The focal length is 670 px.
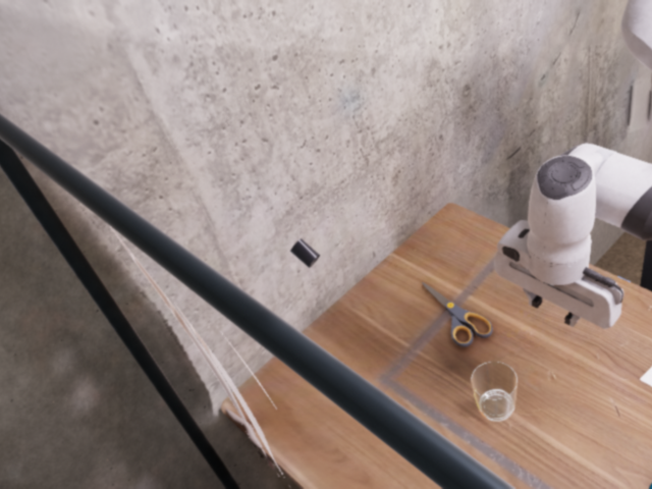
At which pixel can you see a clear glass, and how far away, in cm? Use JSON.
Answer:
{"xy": [491, 375], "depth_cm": 118.5}

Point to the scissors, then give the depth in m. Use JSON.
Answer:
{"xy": [459, 318], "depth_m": 1.344}

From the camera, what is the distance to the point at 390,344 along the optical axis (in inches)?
53.21

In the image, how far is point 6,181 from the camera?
882mm

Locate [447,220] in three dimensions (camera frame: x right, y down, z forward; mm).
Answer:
(288, -57, 1572)

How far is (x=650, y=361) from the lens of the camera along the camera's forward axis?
3.913 feet

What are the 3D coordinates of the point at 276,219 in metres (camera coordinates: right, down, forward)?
(-0.091, -0.046, 1.243)

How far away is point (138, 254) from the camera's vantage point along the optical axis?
1.067 meters

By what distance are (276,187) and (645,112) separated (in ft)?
5.150

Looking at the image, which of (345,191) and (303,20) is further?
(345,191)

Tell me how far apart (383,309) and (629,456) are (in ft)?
1.798

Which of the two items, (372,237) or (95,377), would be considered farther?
(372,237)

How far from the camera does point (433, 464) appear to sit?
11.93 inches

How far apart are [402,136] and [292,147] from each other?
30.0cm

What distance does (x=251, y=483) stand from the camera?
5.016 feet

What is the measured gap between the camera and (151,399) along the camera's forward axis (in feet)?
3.969

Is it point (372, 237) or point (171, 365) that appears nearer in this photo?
point (171, 365)

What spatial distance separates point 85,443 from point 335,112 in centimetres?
70.9

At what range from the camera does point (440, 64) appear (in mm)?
1384
